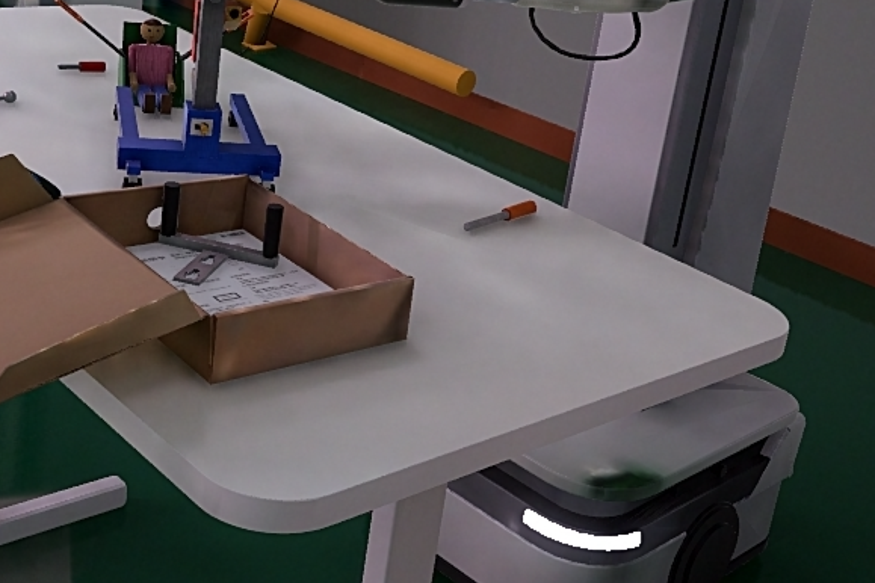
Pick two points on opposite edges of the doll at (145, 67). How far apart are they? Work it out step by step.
Actual size ≈ 4.9 cm
Endpoints: (128, 69), (171, 65)
Size in the image = √((171 - 128)² + (69 - 65)²) = 43 px
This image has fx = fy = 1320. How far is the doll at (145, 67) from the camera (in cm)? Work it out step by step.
Depth = focal length × actual size / size in the image = 1320 × 4.9 / 43 = 150.4 cm
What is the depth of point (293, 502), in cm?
79.4
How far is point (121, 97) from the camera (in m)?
1.400
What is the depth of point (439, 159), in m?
1.469
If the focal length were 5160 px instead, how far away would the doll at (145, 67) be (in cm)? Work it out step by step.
Depth = focal length × actual size / size in the image = 5160 × 4.9 / 43 = 588.0 cm
